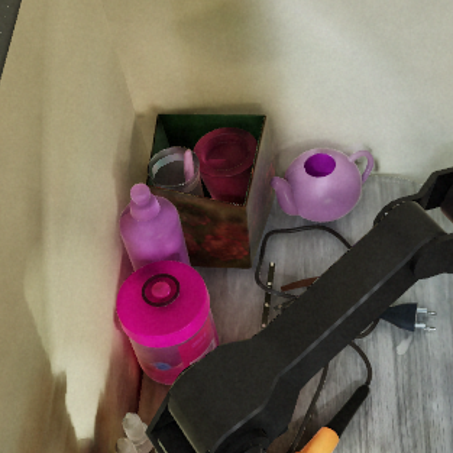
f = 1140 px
The scene depth at the soldering iron is 109 cm.
Width-wise, the purple toy teapot comes in at 10 cm.
The black power cord near (394, 313) appears at a camera distance of 119 cm.
